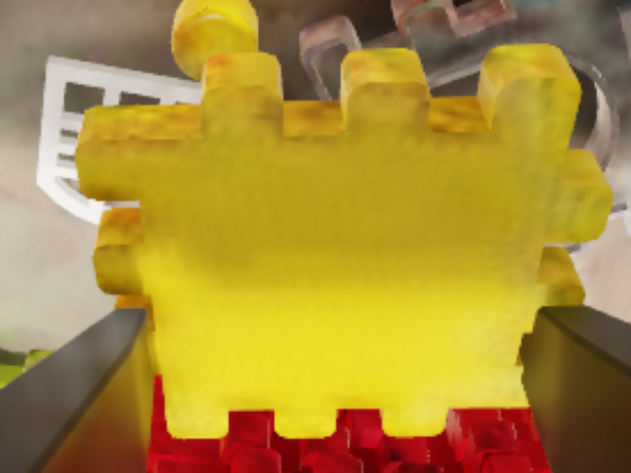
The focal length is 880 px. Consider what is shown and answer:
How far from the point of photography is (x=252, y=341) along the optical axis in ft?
0.343

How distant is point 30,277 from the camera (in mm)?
156

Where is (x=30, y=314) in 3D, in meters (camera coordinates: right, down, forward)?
(-0.054, 0.015, 0.163)

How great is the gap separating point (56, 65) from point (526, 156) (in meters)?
0.070

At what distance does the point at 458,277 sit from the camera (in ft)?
0.326

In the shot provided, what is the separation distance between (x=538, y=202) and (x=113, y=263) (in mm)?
45

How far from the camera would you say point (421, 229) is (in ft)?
0.309

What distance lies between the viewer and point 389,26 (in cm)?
12.6

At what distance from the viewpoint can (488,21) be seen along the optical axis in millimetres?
119

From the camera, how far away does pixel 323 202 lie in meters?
0.091

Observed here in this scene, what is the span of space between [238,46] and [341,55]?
0.015 m

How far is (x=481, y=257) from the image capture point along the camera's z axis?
9.7 cm

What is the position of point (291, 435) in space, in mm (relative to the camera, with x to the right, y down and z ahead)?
(-3, 26, 117)

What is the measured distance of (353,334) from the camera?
105 mm

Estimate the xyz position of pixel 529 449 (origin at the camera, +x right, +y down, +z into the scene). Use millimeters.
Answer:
(38, 38, 170)

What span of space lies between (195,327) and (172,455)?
0.056 meters

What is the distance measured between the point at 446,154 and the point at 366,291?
20mm
